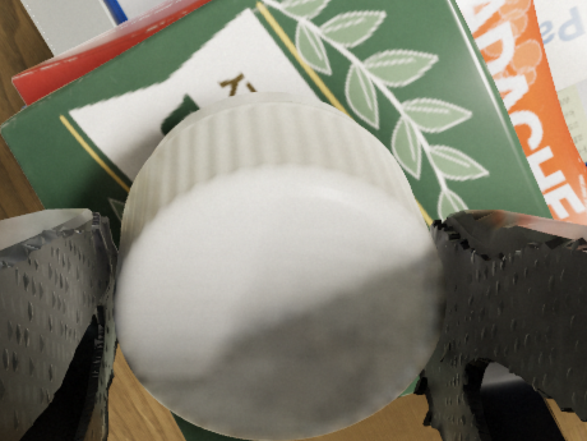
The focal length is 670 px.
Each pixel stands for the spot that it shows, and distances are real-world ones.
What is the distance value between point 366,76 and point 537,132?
44mm

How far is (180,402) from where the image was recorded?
0.061 metres

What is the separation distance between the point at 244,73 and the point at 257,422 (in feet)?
0.140

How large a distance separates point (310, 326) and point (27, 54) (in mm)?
292

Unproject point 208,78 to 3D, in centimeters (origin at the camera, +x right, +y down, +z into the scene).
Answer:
(-1.1, -1.8, 8.4)

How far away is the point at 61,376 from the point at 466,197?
5.9cm

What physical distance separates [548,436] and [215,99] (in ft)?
0.172

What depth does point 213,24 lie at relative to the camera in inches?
3.25

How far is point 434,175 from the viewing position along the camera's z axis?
0.087 metres

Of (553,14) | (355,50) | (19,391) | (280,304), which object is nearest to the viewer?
(19,391)

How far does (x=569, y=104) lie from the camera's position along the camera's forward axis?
176 millimetres

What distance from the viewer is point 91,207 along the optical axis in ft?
0.303

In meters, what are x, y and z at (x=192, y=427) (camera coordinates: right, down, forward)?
(-0.016, 0.033, 0.107)

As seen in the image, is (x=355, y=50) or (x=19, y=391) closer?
(x=19, y=391)

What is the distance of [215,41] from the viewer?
83 millimetres

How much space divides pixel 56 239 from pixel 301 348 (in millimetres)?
25

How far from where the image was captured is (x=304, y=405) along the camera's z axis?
6.2 centimetres

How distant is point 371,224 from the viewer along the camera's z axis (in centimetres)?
5.4

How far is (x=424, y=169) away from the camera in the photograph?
87mm

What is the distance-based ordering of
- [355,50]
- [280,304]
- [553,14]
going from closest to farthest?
[280,304] < [355,50] < [553,14]

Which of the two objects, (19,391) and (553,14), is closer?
(19,391)

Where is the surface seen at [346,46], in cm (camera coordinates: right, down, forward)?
(0.6, -2.1, 8.2)

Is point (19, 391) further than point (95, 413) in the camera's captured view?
No
